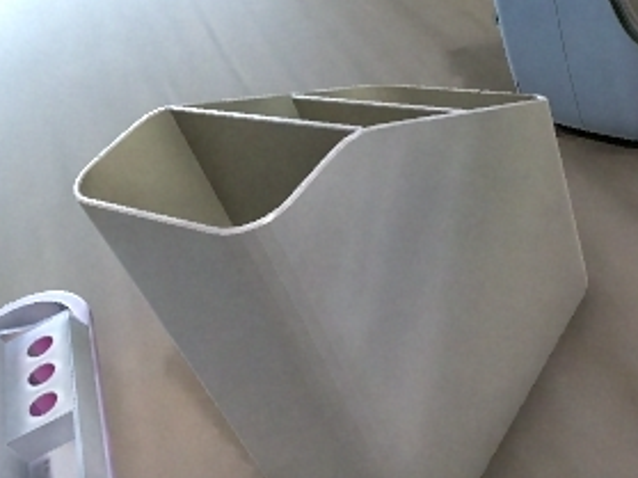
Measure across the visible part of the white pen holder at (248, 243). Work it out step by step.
Real span ~ 11.5 cm
Opposite edges: (205, 389), (557, 149)
Span in pixels = sqrt((557 - 205)**2 + (389 - 149)**2) = 426 px
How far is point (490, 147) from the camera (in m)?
0.224
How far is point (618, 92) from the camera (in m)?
0.313
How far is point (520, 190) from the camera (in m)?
0.239
